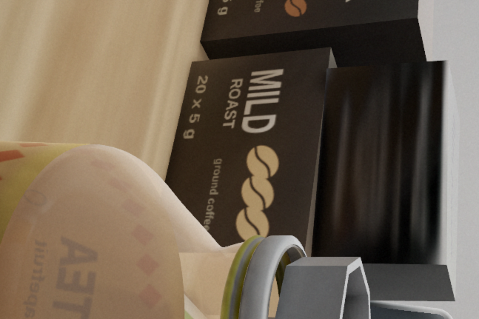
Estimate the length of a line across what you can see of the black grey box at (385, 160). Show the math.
Real span ~ 14.7 cm
Endpoints: (382, 300), (388, 64)
Span in the image = sqrt((388 - 382)**2 + (300 - 64)**2) = 236 px
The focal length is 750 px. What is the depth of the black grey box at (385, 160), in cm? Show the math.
Distance = focal length * real span / span in the image = 750 * 14.7 / 236 = 46.7 cm
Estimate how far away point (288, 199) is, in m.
0.441
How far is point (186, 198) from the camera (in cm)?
46.6
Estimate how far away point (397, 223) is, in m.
0.423
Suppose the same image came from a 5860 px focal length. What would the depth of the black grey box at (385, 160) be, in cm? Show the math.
Distance = focal length * real span / span in the image = 5860 * 14.7 / 236 = 365.0 cm
